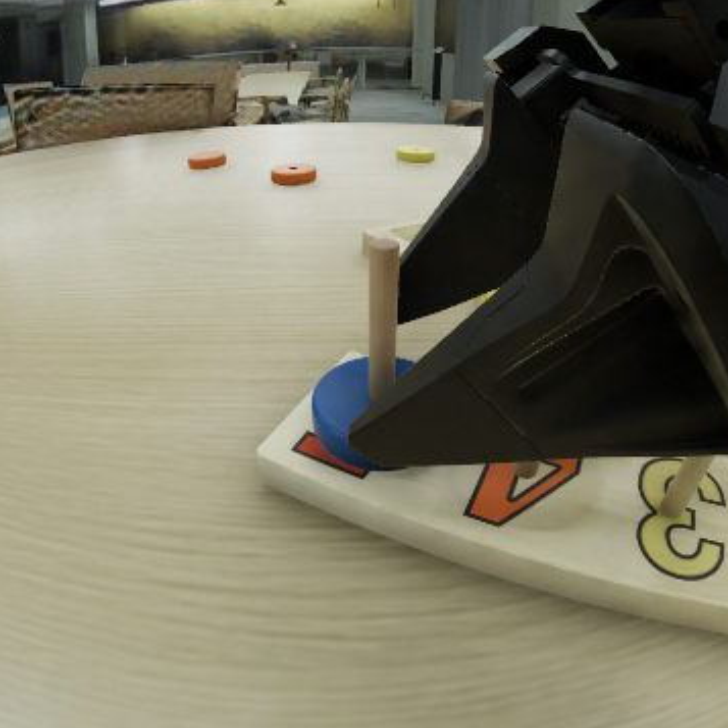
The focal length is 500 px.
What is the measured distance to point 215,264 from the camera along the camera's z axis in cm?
25.0

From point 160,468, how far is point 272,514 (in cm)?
3.9

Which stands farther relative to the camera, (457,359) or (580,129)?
(457,359)

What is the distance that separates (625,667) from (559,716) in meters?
0.020

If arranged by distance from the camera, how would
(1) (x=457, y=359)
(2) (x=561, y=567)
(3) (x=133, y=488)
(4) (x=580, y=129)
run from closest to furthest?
(4) (x=580, y=129)
(1) (x=457, y=359)
(2) (x=561, y=567)
(3) (x=133, y=488)

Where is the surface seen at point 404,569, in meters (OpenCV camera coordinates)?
(0.009, 0.050, 0.114)

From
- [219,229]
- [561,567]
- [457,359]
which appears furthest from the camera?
[219,229]

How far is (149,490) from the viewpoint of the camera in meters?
0.131

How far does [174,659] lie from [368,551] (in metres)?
0.054

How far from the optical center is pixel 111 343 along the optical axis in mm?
189

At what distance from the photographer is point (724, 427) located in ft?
0.216

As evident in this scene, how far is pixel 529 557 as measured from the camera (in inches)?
3.98

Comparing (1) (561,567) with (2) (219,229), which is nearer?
(1) (561,567)

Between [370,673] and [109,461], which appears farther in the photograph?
[109,461]

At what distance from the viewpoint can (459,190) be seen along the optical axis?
0.125 metres

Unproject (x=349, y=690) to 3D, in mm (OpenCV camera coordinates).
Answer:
(-4, 68, 89)

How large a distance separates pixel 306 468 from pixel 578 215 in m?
0.092

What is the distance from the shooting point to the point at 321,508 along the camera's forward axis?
0.127m

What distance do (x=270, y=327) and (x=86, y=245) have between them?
0.167 metres

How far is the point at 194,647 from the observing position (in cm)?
9.5

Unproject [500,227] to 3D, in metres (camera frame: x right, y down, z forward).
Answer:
(0.037, -0.037, 0.129)

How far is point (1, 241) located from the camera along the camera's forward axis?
0.290 metres

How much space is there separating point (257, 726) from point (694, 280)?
0.347 ft
